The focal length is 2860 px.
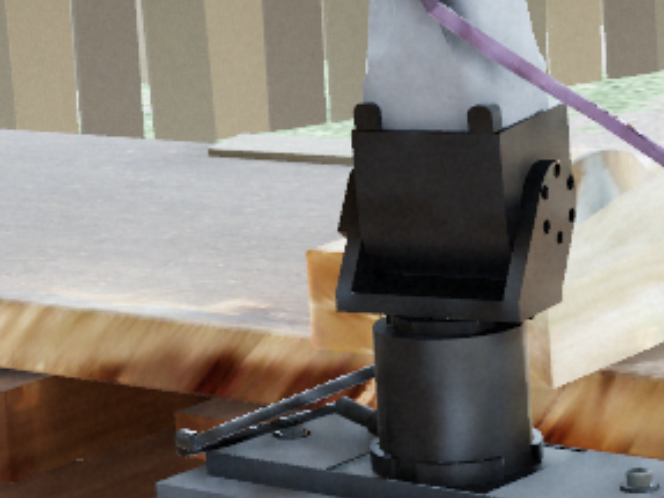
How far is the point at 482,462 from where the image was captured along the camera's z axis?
3.671ft

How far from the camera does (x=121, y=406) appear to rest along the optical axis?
5.638ft

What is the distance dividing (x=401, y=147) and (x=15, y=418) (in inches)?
22.98

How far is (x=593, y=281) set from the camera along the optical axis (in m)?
1.383

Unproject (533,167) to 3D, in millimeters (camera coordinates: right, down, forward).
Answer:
(79, -32, 1124)

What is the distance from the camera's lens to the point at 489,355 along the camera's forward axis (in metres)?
1.117

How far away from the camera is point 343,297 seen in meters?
1.142

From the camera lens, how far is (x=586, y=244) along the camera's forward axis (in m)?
1.441

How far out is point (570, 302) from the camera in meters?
1.368

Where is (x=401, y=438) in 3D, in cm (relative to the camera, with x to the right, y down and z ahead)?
(2.7, 7.5, 112.9)

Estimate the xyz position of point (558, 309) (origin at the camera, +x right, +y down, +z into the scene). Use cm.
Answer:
(10.8, 2.9, 136.1)

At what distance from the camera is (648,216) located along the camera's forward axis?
4.776 ft

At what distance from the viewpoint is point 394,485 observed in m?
1.129
